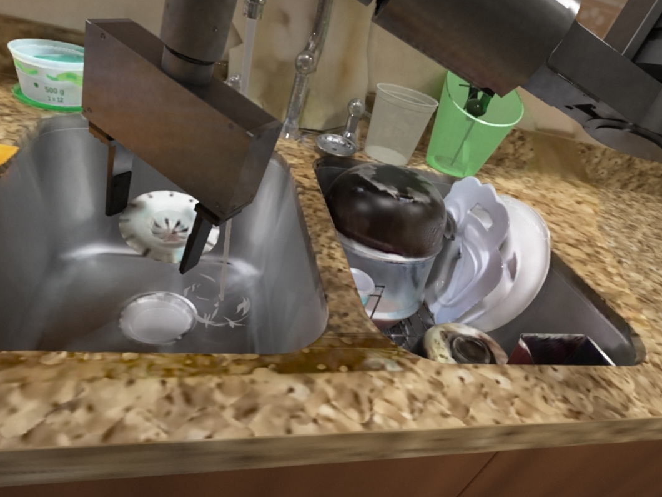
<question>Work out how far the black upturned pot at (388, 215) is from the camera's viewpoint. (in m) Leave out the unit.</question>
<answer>0.605</answer>
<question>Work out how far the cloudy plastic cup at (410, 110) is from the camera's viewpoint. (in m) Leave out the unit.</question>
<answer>0.701</answer>
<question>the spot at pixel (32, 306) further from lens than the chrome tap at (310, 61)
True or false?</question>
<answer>false</answer>
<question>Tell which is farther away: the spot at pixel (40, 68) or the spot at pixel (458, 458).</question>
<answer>spot at pixel (40, 68)</answer>
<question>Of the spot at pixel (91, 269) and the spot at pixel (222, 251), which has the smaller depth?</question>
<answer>spot at pixel (91, 269)</answer>
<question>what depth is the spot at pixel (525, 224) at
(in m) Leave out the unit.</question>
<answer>0.691</answer>
